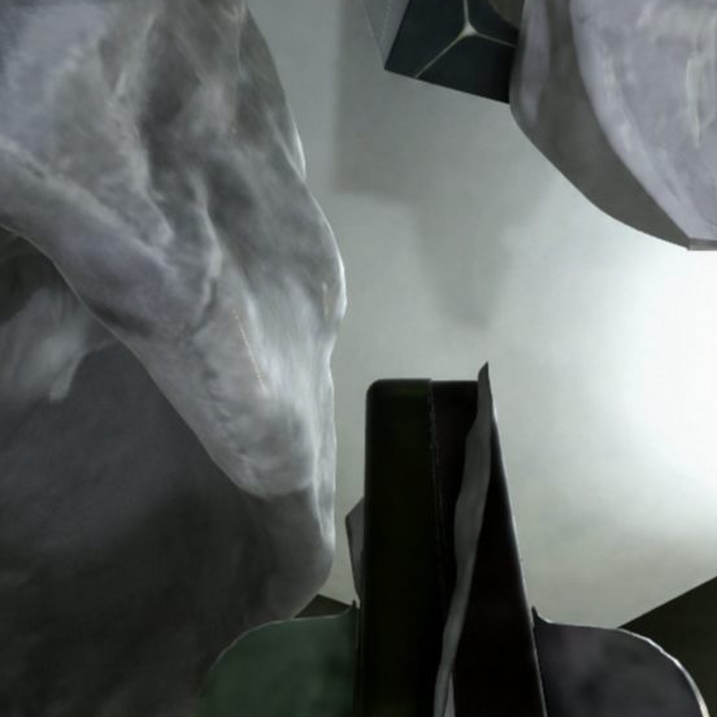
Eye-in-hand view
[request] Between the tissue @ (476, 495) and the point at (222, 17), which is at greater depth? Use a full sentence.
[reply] Given the tissue @ (476, 495) and the point at (222, 17), the farther one from the lens is the point at (222, 17).
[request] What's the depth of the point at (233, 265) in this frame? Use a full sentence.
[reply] In camera coordinates, the point at (233, 265) has a depth of 13.0 cm.
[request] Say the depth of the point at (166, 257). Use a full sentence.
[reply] The point at (166, 257) appears at a camera distance of 11.9 cm.
